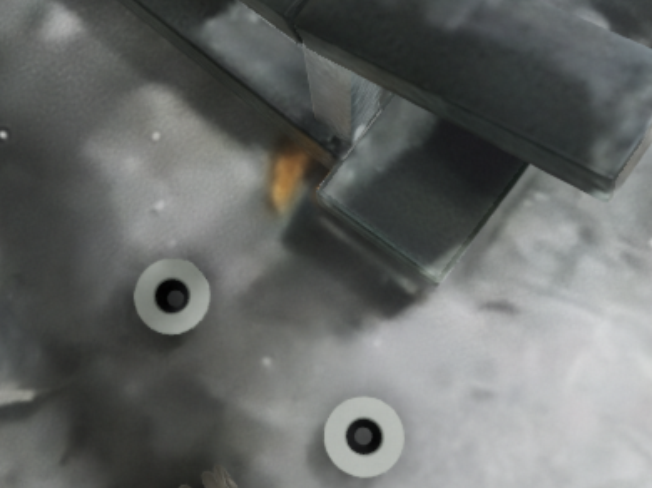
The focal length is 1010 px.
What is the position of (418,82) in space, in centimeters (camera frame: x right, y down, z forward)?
(1.9, -3.3, 21.1)

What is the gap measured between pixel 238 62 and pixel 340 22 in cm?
11.3

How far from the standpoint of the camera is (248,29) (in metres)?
0.331

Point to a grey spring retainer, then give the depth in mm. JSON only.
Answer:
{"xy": [336, 438], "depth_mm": 316}

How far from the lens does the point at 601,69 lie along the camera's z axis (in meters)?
0.201

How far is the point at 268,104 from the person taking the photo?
0.327 m

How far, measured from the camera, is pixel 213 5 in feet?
1.091

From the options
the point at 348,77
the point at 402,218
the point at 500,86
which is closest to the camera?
the point at 500,86

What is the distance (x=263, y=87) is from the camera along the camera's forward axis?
327mm

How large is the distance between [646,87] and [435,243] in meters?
0.126

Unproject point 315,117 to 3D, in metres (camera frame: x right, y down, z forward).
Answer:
(-0.004, -0.040, 0.324)

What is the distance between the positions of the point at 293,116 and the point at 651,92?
14.7 centimetres

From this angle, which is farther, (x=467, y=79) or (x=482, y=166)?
(x=482, y=166)

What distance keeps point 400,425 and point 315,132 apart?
9.6cm

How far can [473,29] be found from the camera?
0.693 ft

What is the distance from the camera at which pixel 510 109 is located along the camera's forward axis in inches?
7.99

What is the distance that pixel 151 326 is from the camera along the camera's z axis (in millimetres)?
323

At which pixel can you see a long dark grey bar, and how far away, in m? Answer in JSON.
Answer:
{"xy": [408, 24], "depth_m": 0.216}
